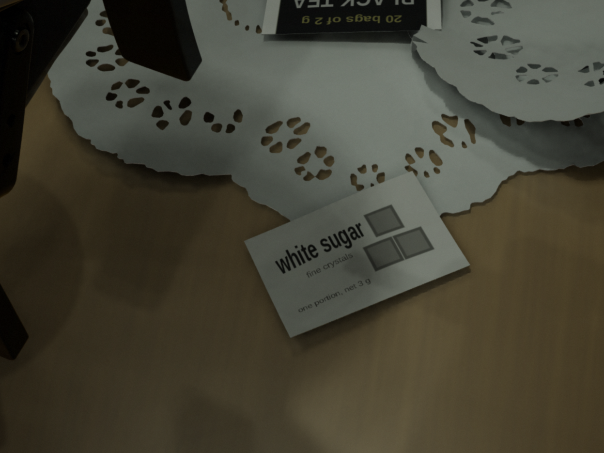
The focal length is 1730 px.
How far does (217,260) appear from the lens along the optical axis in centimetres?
51.2

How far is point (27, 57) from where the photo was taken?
1.173ft

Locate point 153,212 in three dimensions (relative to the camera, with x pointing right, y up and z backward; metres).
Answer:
(-0.045, 0.004, -0.523)

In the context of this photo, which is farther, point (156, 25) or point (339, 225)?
point (339, 225)

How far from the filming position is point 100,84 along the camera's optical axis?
54.2 centimetres

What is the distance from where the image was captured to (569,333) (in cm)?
48.9

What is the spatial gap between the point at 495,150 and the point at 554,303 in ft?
0.18

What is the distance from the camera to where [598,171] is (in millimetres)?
515

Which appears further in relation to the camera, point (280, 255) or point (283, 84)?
point (283, 84)

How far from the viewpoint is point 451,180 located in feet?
1.70

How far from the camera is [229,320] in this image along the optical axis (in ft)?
1.64

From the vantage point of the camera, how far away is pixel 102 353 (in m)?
0.50

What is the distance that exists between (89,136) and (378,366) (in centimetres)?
11.7

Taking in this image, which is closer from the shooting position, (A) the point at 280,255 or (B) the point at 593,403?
(B) the point at 593,403

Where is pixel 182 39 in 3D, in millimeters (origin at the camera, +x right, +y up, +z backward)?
(-30, 47, -439)

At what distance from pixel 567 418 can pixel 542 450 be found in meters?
0.01

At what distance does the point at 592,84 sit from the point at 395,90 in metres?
0.06
